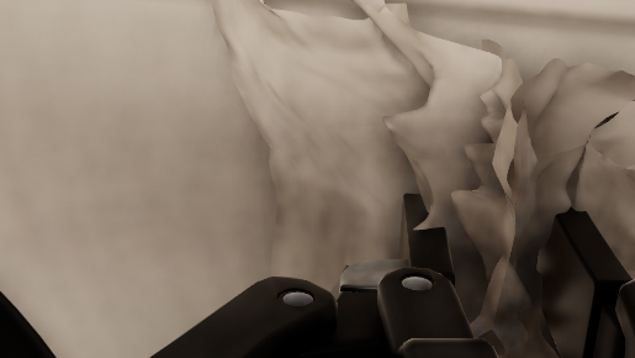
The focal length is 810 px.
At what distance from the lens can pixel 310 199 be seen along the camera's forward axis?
16.3 centimetres

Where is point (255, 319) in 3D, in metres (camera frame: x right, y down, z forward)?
(-0.008, 0.019, 0.111)

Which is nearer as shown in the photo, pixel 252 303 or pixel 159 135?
pixel 252 303

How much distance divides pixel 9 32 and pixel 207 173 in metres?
0.05

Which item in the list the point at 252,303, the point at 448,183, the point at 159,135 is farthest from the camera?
the point at 159,135

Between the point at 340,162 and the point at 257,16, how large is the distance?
0.03 meters

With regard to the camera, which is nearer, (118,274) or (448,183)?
(448,183)

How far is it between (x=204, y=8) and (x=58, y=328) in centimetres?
8.2

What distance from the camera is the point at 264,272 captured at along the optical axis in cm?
18.0

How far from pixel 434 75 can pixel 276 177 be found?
36mm

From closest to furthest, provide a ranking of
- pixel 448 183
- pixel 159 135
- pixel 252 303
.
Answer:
pixel 252 303 → pixel 448 183 → pixel 159 135

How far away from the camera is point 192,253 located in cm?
17.9

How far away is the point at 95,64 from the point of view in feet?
0.54

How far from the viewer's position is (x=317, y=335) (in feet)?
0.37

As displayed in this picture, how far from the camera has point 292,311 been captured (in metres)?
0.11

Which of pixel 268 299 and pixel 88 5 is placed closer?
pixel 268 299

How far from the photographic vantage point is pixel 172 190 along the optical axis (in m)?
0.17

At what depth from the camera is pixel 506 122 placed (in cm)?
12.6

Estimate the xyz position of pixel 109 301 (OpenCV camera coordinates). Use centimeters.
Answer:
(-4.7, 2.7, 18.5)

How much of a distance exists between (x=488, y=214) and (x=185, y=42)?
0.226 ft

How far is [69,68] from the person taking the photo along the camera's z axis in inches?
6.50

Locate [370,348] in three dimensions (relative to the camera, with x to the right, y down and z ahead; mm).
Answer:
(8, 25, 118)

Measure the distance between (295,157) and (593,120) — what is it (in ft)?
0.19
